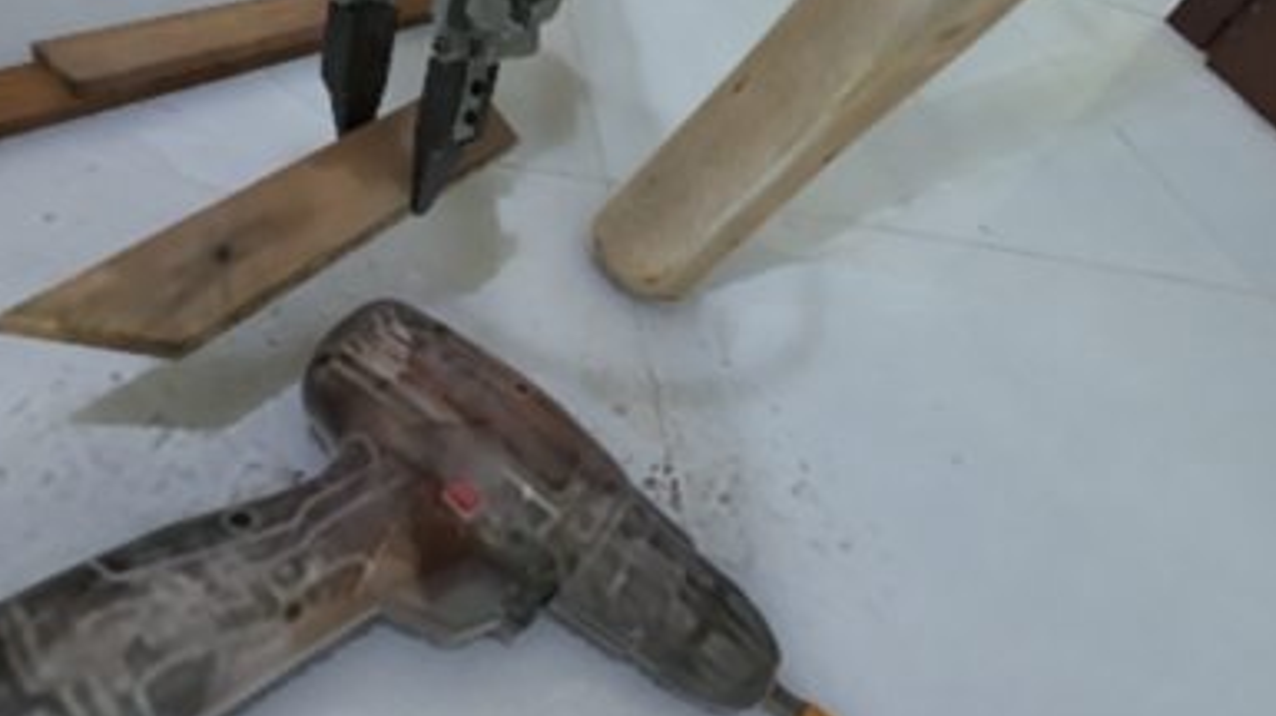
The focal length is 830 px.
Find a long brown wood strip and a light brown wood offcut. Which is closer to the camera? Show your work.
Long brown wood strip: at (34, 97), depth ≈ 35.6 cm
Light brown wood offcut: at (183, 286), depth ≈ 23.8 cm
Depths: 23.8 < 35.6
Closer to the camera: light brown wood offcut
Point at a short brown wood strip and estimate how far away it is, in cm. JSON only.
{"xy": [107, 48], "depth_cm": 37.9}
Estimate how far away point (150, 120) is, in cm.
38.1
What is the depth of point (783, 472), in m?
0.346
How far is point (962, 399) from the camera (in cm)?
41.2
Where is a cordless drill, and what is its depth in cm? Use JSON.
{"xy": [154, 648], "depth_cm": 19.4}
